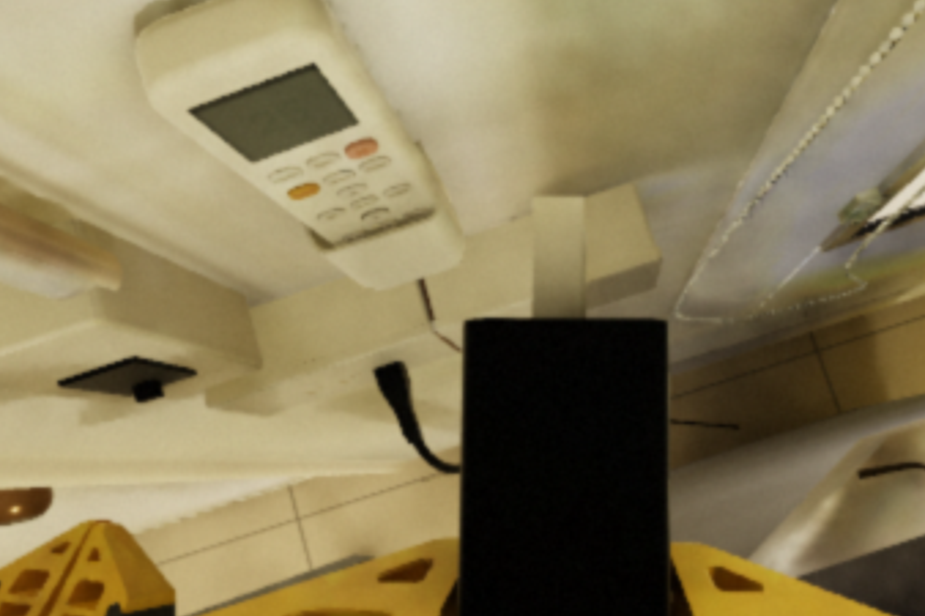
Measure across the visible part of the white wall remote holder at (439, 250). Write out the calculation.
Actual size ≈ 5.4 cm
Edges: (326, 258), (459, 237)
Apparent size = √((459 - 326)² + (258 - 237)²) = 135 px
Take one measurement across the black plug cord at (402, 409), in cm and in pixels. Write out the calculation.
Actual size ≈ 4.7 cm
Edges: (388, 364), (414, 443)
Apparent size = √((414 - 388)² + (443 - 364)²) = 83 px
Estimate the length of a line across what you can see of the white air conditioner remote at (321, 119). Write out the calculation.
Actual size ≈ 4.7 cm
Edges: (238, 173), (377, 85)
Apparent size = √((377 - 238)² + (173 - 85)²) = 165 px
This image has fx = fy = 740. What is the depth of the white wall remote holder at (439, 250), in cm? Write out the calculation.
Depth = focal length × actual size / apparent size = 740 × 5.4 / 135 = 29.6 cm
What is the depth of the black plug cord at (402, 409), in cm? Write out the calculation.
Depth = focal length × actual size / apparent size = 740 × 4.7 / 83 = 41.9 cm
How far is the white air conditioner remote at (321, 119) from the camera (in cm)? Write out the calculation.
Depth = focal length × actual size / apparent size = 740 × 4.7 / 165 = 21.1 cm
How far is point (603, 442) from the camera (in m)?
0.076
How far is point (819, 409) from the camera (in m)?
1.599
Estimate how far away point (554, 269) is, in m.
0.086
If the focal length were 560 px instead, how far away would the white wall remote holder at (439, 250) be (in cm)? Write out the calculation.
Depth = focal length × actual size / apparent size = 560 × 5.4 / 135 = 22.4 cm
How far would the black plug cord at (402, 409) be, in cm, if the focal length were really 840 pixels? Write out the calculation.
Depth = focal length × actual size / apparent size = 840 × 4.7 / 83 = 47.6 cm
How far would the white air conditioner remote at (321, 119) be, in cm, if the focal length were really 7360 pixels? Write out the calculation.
Depth = focal length × actual size / apparent size = 7360 × 4.7 / 165 = 209.6 cm
